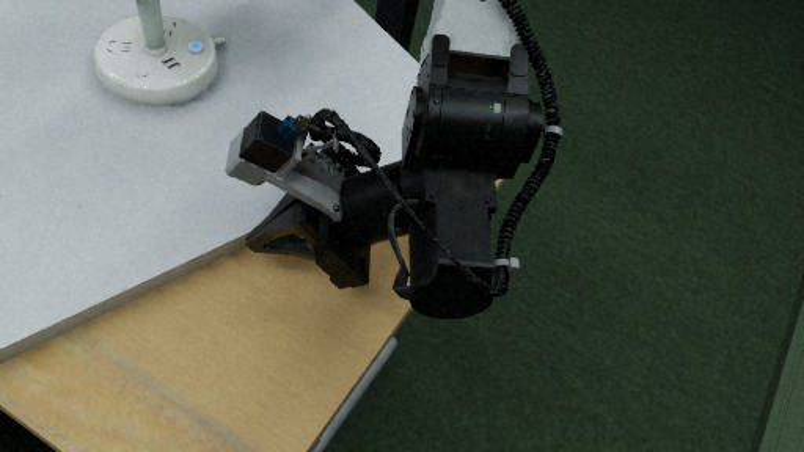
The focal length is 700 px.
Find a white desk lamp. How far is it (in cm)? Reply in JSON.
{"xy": [162, 49], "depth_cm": 69.3}
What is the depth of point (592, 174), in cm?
157.7
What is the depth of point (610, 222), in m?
1.499
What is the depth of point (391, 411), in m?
1.161
